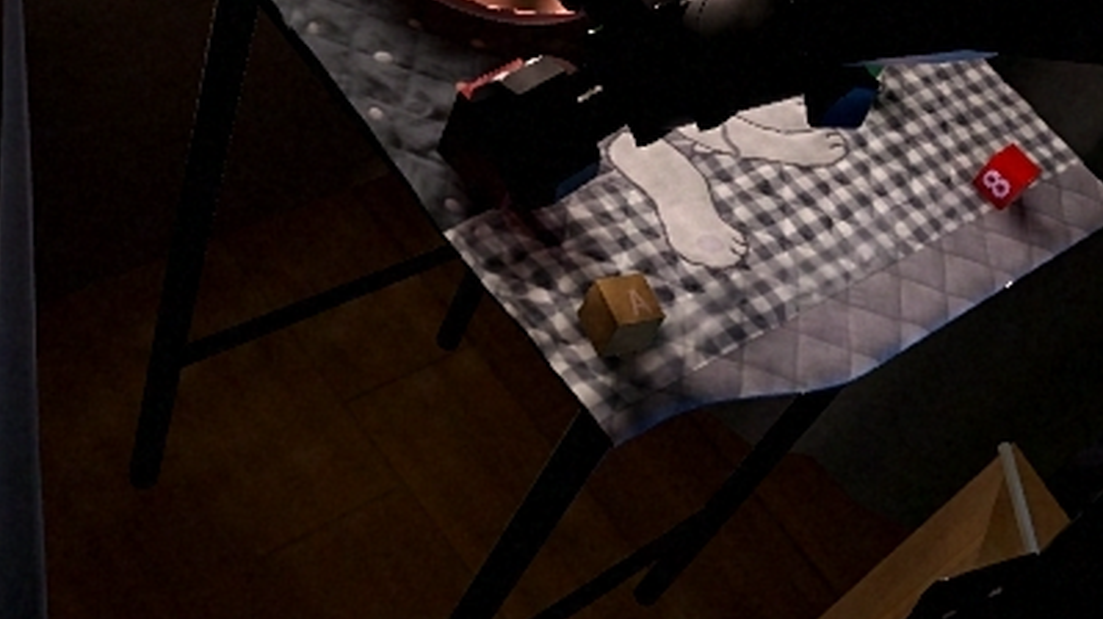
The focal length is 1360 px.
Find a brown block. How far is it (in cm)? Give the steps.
Pixel: (631, 313)
Endpoints: (586, 330), (654, 296)
Size in the image = √((654 − 586)² + (330 − 296)²) = 76 px
Actual size ≈ 4.1 cm
Depth = focal length × actual size ÷ size in the image = 1360 × 4.1 ÷ 76 = 73.4 cm
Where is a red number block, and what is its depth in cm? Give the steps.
Pixel: (1013, 178)
Endpoints: (987, 198), (1025, 155)
Size in the image = √((1025 − 987)² + (198 − 155)²) = 57 px
Actual size ≈ 3.9 cm
Depth = focal length × actual size ÷ size in the image = 1360 × 3.9 ÷ 57 = 93.1 cm
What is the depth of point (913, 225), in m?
0.892
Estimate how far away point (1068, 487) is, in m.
1.029
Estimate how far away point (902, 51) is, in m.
0.517
